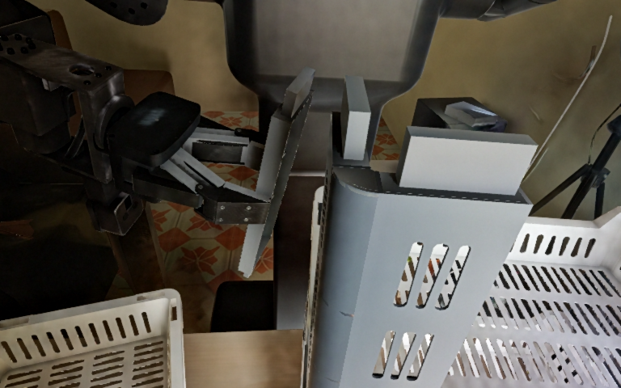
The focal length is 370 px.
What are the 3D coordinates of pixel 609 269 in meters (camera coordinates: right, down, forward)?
(0.384, 0.097, 0.476)

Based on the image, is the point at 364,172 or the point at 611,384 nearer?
the point at 364,172

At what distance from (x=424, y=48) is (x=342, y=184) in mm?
389

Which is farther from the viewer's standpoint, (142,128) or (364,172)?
(142,128)

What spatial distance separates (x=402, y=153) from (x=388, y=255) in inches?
1.52

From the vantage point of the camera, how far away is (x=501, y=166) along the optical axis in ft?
0.389

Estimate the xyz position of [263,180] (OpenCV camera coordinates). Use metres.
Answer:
(-0.036, -0.010, 0.281)

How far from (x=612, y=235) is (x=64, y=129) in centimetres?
62.5

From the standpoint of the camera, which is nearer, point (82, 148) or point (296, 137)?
point (296, 137)

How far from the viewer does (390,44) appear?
0.435 m

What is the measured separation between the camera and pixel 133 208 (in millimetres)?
388

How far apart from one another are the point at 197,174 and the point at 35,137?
153 mm

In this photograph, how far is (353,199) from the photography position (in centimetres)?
12.5

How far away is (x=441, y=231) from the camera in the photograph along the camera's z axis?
0.422ft

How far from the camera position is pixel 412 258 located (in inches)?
18.59

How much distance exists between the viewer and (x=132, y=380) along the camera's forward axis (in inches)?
21.54

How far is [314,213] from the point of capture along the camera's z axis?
0.408 meters

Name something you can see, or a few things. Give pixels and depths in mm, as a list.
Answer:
- grey corner post (468,185): 123 mm
- black tripod light stand (595,174): 886 mm
- white basket (172,340): 518 mm
